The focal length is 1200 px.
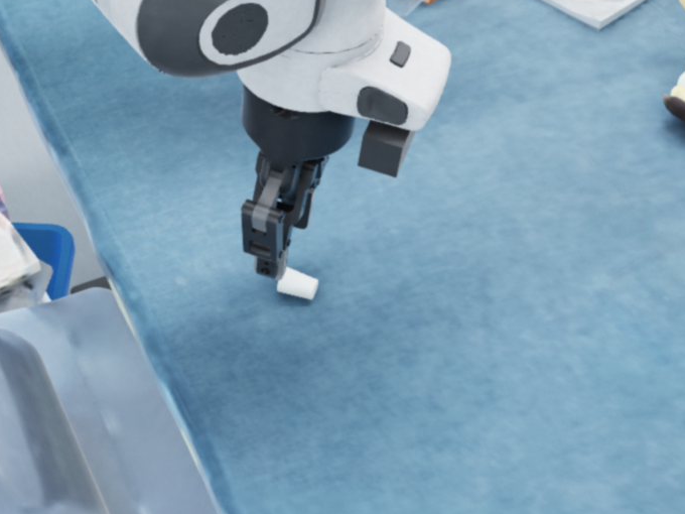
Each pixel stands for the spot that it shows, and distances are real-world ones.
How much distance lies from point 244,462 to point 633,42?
1.918ft

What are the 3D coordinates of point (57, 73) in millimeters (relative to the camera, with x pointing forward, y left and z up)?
(1085, 257, 166)

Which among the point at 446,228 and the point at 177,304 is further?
the point at 446,228

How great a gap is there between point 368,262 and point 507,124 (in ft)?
0.69

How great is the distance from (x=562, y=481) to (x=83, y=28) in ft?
2.05

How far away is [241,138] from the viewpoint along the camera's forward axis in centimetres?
103.2

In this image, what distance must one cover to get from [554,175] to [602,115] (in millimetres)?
95

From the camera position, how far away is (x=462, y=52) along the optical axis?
3.682 ft

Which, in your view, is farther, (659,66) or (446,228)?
(659,66)

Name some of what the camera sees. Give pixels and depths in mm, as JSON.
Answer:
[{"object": "white stopper", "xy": [285, 285], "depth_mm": 901}]

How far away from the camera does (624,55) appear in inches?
44.35

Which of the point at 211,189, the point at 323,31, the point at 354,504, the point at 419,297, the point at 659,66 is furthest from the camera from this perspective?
the point at 659,66

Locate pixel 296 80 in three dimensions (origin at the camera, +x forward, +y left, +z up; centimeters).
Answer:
(70.6, 2.7, 10.4)

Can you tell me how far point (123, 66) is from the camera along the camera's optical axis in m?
1.09

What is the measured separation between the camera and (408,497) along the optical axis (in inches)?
31.35

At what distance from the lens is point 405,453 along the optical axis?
0.82m

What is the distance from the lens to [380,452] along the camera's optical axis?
2.689 ft

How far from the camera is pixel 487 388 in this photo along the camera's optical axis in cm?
85.9
